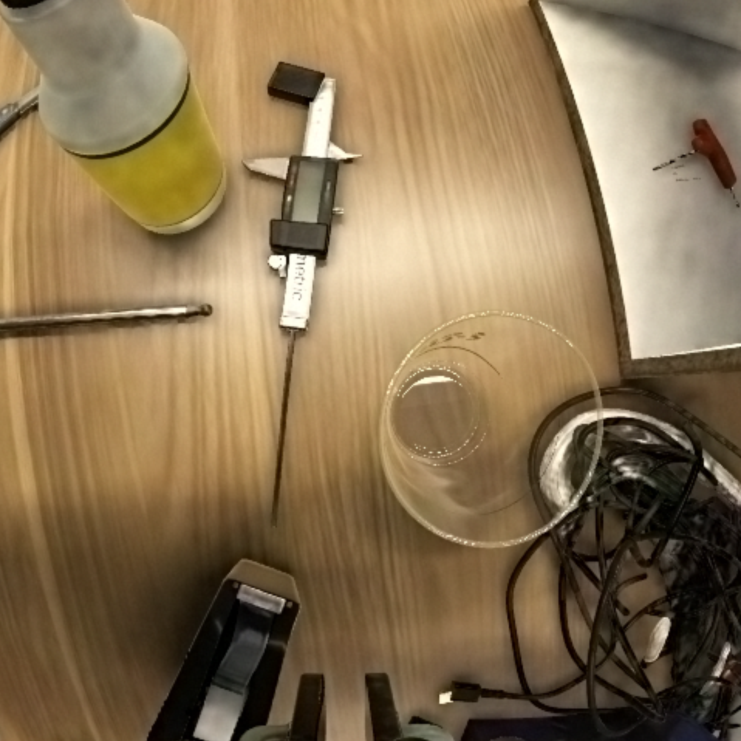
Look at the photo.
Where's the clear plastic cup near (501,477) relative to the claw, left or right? right
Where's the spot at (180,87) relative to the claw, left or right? left
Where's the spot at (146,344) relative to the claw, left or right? left
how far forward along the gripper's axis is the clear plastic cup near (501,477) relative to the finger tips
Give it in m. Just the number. 0.105
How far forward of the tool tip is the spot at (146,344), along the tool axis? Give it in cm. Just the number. 14.8
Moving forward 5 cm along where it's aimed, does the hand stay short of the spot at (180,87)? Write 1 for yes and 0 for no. 0
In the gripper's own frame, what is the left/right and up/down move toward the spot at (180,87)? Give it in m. left: 0.066 and up: 0.215
